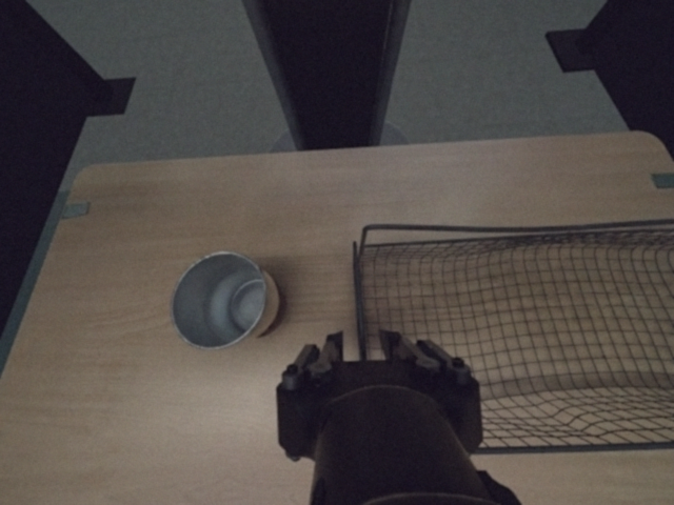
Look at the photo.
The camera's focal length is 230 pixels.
* **finger alignment to the silver metal cup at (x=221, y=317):** Left by 14.3 cm; up by 0.9 cm.
* **the silver metal cup forward separation from fingertips along the approach axis:** 1.1 cm.
* **the point at (x=498, y=366) side relative to gripper (left/right):** Right.
* **Euclidean distance to the point at (x=73, y=223) from fingertips:** 40.0 cm.
* **alignment offset from the tool axis to the point at (x=156, y=355):** Left by 22.0 cm; down by 3.5 cm.
* **fingertips to the point at (x=498, y=366) along approach axis:** 1.3 cm.
* **camera range to the point at (x=156, y=355):** 25.1 cm.
